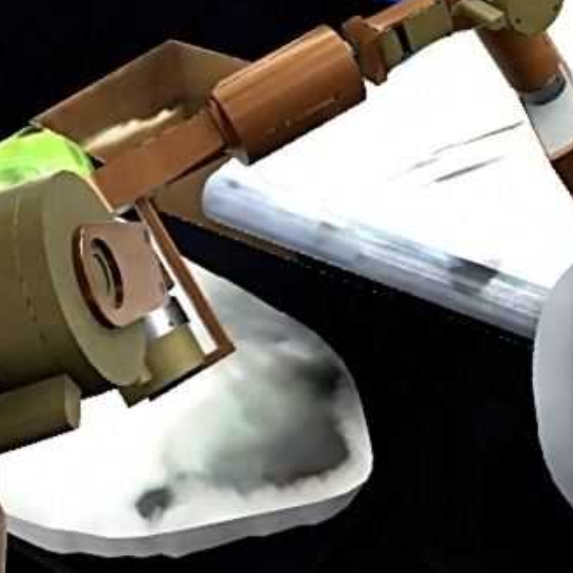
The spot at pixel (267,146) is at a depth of 88 cm.
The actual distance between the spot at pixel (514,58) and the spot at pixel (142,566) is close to 76 cm.
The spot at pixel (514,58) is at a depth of 98 cm.
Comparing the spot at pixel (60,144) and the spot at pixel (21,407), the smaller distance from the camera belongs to the spot at pixel (21,407).
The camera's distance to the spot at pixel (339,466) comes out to 144 cm.
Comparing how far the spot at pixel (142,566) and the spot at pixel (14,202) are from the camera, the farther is the spot at pixel (142,566).
